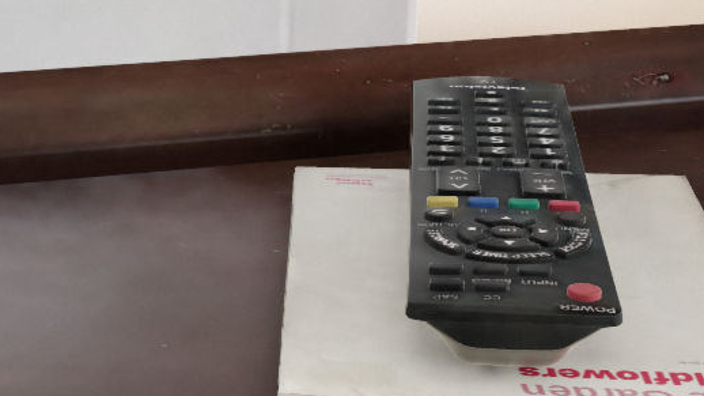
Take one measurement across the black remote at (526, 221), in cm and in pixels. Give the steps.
Physical span ≈ 4.9 cm
Opposite edges: (407, 221), (597, 221)
Span in the image = 597 − 407 = 190 px
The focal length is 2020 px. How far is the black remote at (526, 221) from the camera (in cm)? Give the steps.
Depth = focal length × physical span / span in the image = 2020 × 4.9 / 190 = 52.1 cm
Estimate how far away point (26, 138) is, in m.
0.65
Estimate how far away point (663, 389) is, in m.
0.48
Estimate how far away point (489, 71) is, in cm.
70.0
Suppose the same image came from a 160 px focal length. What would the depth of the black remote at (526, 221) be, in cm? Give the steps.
Depth = focal length × physical span / span in the image = 160 × 4.9 / 190 = 4.1 cm
